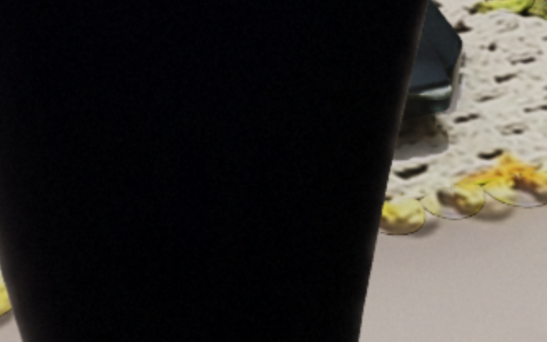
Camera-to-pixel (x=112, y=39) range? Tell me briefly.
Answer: Pixel (x=112, y=39) sits about 5 centimeters away.
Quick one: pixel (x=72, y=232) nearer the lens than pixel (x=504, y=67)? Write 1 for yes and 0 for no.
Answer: 1
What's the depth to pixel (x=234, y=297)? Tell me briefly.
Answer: About 7 centimeters.
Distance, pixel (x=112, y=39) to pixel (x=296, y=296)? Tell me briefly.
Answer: They're about 2 centimeters apart.
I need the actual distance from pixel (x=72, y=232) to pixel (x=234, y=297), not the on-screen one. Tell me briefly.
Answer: It's about 1 centimeter.
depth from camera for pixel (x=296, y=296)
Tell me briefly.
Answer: Its depth is about 7 centimeters.
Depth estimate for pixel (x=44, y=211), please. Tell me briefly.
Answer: Close to 6 centimeters.
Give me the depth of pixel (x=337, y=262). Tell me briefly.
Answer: The depth is 7 centimeters.
